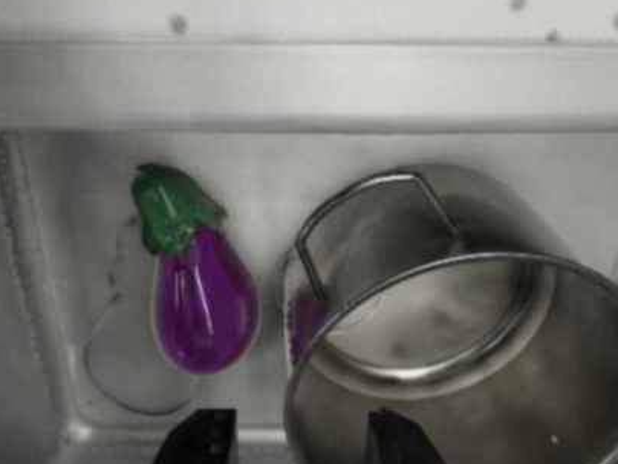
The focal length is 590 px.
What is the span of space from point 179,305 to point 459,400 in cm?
10.7

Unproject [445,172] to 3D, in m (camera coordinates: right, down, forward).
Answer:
(0.040, -0.017, 0.179)

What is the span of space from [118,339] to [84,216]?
51mm

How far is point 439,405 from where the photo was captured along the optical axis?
8.49 inches

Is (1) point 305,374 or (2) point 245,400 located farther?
(2) point 245,400

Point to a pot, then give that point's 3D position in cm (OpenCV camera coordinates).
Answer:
(455,271), at (5.0, 1.4, 20.9)

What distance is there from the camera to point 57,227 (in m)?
0.193

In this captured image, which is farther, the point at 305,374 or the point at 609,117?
the point at 305,374

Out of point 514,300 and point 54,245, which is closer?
point 54,245

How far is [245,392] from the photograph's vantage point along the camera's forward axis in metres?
0.229

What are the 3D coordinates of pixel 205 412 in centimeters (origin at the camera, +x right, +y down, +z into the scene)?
(-2.3, 4.1, 12.9)

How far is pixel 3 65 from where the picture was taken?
0.338 ft

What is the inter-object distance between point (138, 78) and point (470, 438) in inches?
6.26

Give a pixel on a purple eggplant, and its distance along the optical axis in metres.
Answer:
(191, 273), 0.184 metres

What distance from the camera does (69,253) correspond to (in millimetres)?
197

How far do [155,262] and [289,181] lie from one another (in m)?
0.055

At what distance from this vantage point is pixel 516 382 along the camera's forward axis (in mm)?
206

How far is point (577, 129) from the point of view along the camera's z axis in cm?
11.6

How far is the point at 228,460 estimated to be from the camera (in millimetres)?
117
